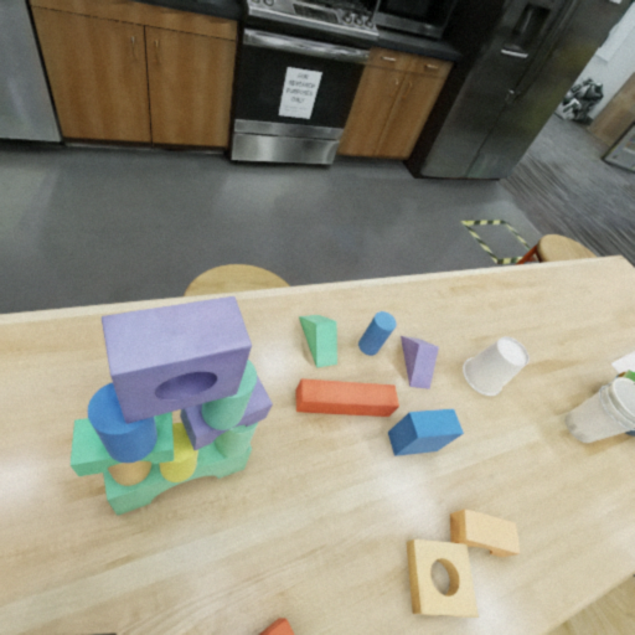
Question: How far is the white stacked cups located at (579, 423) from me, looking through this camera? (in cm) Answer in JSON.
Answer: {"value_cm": 66.9}

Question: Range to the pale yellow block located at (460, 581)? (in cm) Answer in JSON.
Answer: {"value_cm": 47.2}

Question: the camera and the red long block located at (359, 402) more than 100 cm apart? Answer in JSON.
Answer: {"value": false}

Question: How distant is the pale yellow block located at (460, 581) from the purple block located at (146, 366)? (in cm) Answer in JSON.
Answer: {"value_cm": 48.0}

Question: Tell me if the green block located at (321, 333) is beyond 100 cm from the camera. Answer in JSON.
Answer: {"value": false}

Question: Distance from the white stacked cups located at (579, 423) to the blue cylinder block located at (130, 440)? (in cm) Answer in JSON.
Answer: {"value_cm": 71.5}

